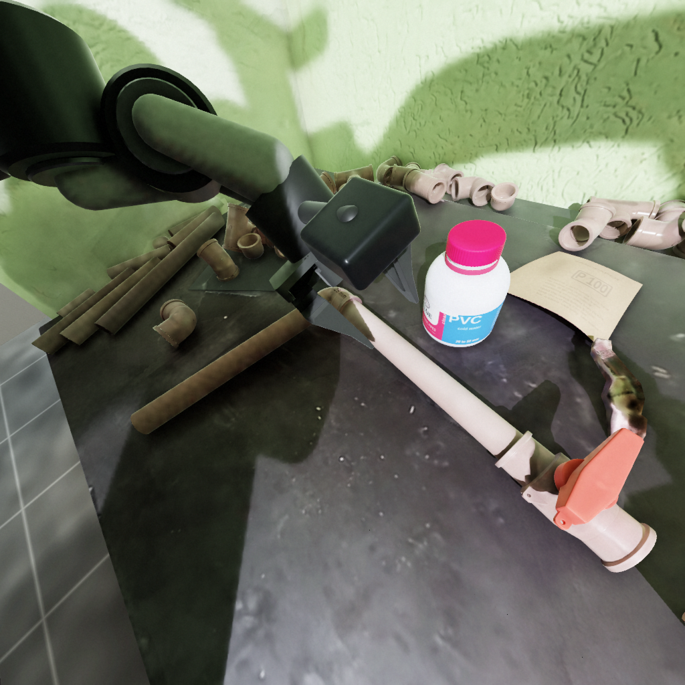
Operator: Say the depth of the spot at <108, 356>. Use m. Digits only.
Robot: 0.374
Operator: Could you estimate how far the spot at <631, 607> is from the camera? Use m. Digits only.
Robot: 0.164
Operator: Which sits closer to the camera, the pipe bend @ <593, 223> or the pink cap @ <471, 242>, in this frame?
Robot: pink cap
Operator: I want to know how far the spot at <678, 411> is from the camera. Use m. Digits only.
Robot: 0.218
